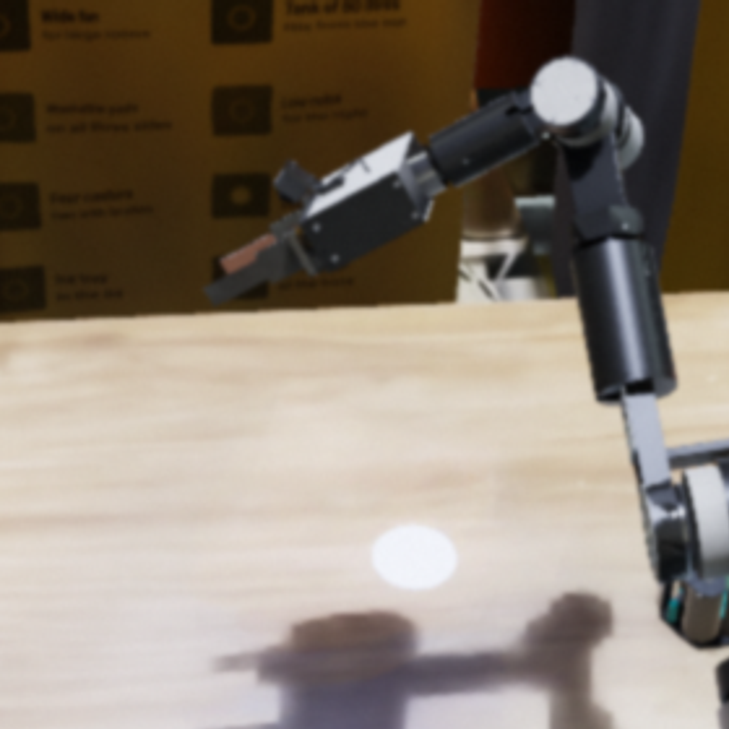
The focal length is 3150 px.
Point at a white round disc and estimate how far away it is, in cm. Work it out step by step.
Location: (420, 555)
Opposite edges: (372, 558), (455, 558)
Size in the image = 455 - 372 = 83 px
True size ~ 7.5 cm
Depth = focal length * true size / size in the image = 3150 * 7.5 / 83 = 284.6 cm
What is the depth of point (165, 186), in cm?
310.4
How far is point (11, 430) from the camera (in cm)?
291.5
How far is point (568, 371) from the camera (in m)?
3.043
